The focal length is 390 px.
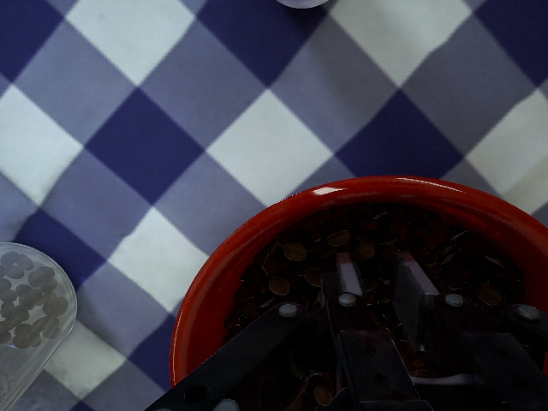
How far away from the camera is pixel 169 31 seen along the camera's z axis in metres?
0.17

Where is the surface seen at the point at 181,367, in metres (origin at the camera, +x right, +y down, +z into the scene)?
(-0.036, 0.063, 0.153)

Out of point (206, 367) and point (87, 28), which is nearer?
point (206, 367)

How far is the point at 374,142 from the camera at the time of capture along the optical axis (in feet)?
0.59

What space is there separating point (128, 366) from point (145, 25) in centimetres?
18.0

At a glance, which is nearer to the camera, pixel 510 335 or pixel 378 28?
pixel 510 335

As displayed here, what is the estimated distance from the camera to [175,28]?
0.568 feet

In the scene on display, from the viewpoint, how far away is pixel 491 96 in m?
0.17

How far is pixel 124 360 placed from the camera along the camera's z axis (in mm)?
222

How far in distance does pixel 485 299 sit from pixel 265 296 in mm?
95

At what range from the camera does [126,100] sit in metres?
0.18

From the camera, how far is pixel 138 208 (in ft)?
0.65

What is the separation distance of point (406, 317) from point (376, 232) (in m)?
0.04

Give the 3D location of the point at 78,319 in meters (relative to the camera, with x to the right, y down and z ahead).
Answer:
(-0.108, 0.063, 0.216)

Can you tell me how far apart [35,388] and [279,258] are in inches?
6.83

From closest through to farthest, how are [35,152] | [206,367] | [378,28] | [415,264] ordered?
[206,367] → [415,264] → [378,28] → [35,152]

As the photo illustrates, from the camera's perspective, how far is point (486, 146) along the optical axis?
0.18 m

